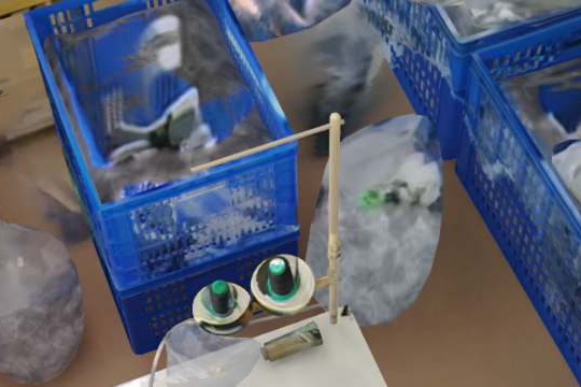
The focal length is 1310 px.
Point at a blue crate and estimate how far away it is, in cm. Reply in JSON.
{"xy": [516, 128], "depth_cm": 326.5}
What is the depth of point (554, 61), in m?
3.56
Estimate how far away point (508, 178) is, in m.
3.48
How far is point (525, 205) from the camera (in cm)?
342.7
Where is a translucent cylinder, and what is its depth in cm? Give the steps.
Position in the image: (310, 334)
Endpoints: (260, 352), (319, 332)
Size in pixels = sqrt((319 - 260)^2 + (352 - 332)^2) = 62 px
Real size ≈ 12.6 cm
Distance from the camera = focal length * real size / size in pixels = 1310 * 12.6 / 62 = 266.2 cm
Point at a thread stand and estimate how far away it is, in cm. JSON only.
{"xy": [331, 280], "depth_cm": 250.7}
